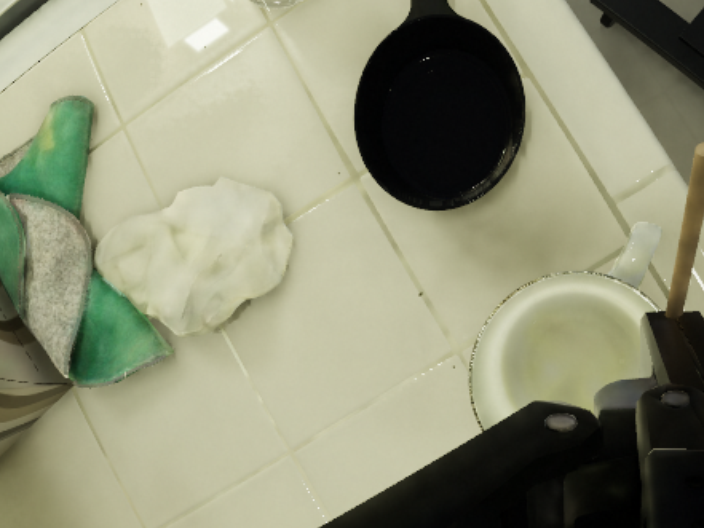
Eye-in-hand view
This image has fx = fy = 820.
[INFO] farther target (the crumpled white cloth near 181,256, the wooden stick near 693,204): The crumpled white cloth.
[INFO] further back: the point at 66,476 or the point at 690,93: The point at 690,93.
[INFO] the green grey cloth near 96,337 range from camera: 479 mm.
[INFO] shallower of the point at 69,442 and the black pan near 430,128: The black pan near 430,128.
